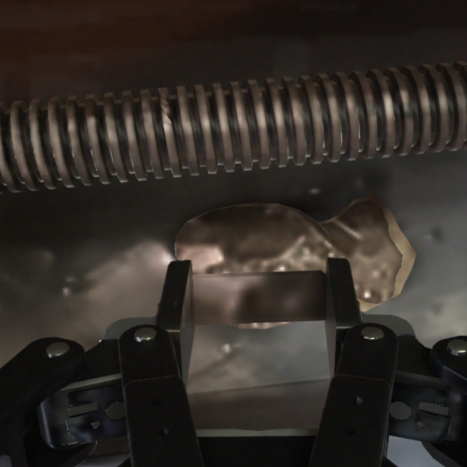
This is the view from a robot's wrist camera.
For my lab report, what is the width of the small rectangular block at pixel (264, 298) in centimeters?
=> Measured across, the small rectangular block at pixel (264, 298) comes to 1.4 centimetres.
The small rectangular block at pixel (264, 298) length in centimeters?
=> In the real world, the longest dimension of the small rectangular block at pixel (264, 298) is about 3.7 centimetres.
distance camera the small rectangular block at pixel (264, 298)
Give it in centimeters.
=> In camera coordinates, the small rectangular block at pixel (264, 298) has a depth of 21.3 centimetres.
